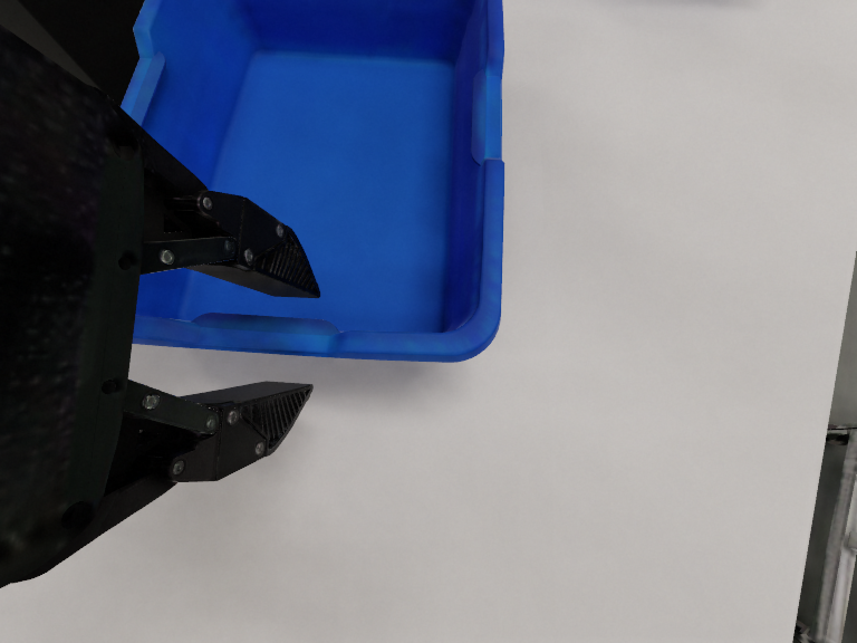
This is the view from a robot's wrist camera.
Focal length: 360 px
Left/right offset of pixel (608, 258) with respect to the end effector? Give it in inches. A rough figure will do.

Right: 8 inches

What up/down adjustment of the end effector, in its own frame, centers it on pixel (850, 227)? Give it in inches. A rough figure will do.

Up: 4 inches

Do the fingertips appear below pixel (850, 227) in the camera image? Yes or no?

Yes

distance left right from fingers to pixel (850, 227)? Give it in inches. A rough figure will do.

Right: 16 inches

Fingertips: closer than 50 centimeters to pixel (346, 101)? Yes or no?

Yes

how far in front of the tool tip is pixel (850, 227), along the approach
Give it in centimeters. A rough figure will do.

13 centimeters

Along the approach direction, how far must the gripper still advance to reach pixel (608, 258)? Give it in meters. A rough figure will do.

0.10 meters

